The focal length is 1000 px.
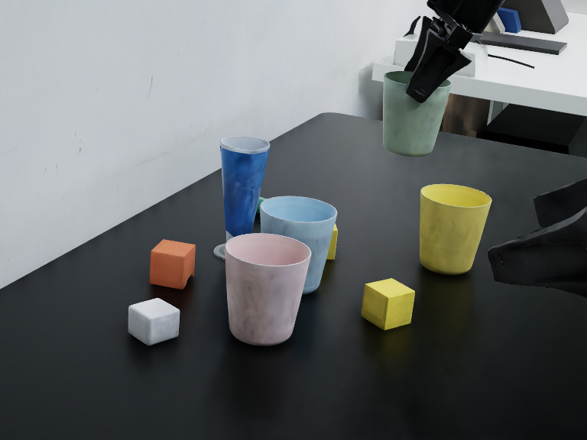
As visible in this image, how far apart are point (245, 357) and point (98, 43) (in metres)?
0.37

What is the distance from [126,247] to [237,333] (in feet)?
0.78

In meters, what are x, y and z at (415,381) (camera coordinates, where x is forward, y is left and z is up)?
(0.843, -0.103, -0.137)

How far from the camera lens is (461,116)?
215.5 centimetres

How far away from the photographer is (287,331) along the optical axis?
2.881 ft

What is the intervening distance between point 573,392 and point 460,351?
10.6 centimetres

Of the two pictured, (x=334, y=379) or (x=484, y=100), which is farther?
(x=484, y=100)

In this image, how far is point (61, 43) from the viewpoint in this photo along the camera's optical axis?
958 millimetres

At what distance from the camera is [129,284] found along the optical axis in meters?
0.98

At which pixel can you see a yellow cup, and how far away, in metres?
[442, 253], 1.056 metres

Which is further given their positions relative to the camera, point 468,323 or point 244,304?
point 468,323

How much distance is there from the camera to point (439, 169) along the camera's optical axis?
145.1 cm

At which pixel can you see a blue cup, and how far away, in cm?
[251,166], 102.1 cm

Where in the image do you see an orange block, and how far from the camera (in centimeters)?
[167, 254], 96.6 centimeters

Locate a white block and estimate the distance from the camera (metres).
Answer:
(163,321), 0.860 metres

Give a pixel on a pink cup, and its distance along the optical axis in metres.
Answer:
[256,290], 0.847 metres

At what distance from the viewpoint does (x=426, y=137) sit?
1.10m

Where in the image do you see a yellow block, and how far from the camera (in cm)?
(384, 296), 92.2 cm

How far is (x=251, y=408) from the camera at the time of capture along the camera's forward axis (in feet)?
2.56

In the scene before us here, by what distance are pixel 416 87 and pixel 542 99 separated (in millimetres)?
762

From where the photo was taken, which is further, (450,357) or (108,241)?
(108,241)

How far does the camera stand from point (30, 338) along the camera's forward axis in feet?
2.81

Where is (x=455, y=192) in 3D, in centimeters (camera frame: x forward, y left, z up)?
(110.1, -17.9, 3.1)
